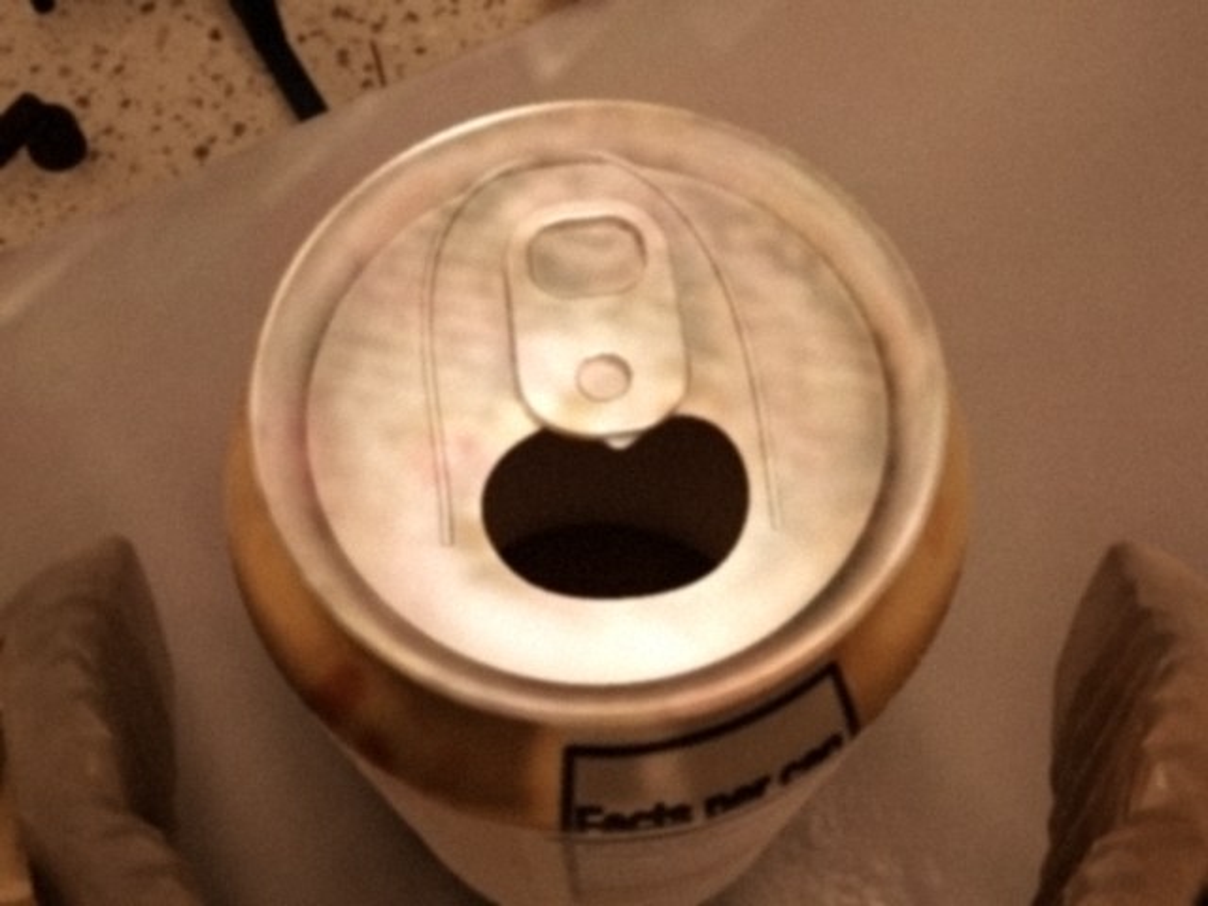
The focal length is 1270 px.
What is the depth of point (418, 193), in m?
0.111
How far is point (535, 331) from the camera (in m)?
0.105
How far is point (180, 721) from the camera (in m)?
0.211
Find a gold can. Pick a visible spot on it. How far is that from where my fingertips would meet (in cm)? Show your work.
Where the fingertips would meet: pixel (616, 551), depth ≈ 15.5 cm
Gold can: pixel (655, 563), depth ≈ 21.0 cm
Forward = object depth − fingertip depth = 21.0 − 15.5 = 5.5 cm
Right of the fingertips ≈ 0.7 cm
Down from the fingertips ≈ 0.6 cm
Total distance = √(forward² + right² + down²) = √(5.5² + 0.7² + 0.6²) = 5.6 cm
